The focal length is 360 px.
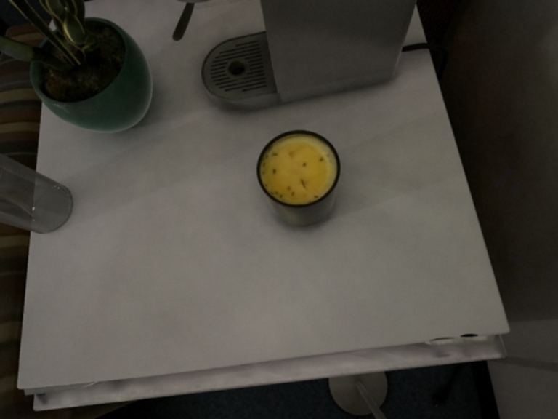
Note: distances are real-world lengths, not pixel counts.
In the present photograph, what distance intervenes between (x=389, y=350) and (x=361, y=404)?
0.659 meters

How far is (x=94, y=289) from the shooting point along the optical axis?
1.562ft

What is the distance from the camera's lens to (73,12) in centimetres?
42.6

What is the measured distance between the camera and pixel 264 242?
469 millimetres

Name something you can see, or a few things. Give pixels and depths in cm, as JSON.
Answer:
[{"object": "black power cord", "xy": [410, 47], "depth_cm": 50.1}, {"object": "green plant", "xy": [83, 76], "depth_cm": 46.0}]

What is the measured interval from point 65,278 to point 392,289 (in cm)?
42.7

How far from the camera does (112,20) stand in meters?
0.603

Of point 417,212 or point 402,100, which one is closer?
point 417,212

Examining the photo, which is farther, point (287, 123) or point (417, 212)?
point (287, 123)

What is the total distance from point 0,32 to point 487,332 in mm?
1542

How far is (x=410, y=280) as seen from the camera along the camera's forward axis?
0.437 metres

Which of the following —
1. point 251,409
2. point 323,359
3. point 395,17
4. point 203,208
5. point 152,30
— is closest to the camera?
point 395,17

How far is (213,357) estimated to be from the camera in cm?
43.6

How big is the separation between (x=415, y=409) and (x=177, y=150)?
94.5cm

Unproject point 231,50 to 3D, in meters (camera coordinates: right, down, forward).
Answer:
(-0.069, -0.231, 0.526)

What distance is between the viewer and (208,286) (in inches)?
18.14

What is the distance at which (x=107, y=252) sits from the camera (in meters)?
0.489

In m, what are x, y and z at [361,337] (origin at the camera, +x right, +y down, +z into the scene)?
(0.097, 0.151, 0.425)
